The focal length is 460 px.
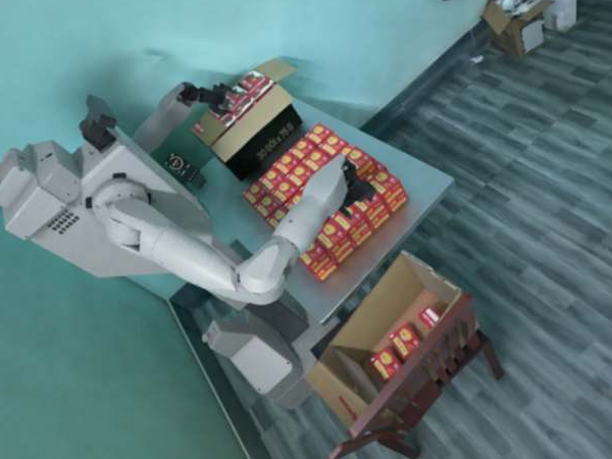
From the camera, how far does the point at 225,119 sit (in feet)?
6.922

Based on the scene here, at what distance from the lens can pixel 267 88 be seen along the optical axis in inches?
82.28

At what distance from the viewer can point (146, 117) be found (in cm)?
220.0

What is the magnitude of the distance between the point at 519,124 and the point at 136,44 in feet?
6.963

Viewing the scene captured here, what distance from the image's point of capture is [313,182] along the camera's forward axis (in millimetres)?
1302

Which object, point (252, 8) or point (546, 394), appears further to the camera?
point (252, 8)

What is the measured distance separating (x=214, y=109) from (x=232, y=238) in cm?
112.3

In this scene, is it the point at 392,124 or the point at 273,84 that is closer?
the point at 273,84

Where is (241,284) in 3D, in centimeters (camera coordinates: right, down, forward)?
(-16.3, 13.7, 114.8)

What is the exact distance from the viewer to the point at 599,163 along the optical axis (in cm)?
233.6

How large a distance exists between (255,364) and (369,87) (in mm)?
1764

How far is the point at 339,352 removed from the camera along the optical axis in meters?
1.666

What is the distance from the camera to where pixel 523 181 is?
2479 mm

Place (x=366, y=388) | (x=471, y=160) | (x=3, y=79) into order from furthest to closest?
(x=471, y=160) → (x=3, y=79) → (x=366, y=388)

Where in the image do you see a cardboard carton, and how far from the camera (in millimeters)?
(266, 113), 2045 millimeters

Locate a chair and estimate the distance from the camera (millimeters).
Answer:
[418, 393], 1540 millimeters

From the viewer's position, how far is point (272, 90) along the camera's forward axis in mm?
2076

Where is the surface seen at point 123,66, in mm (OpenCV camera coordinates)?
(-801, -716, 2028)

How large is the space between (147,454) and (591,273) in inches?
78.95
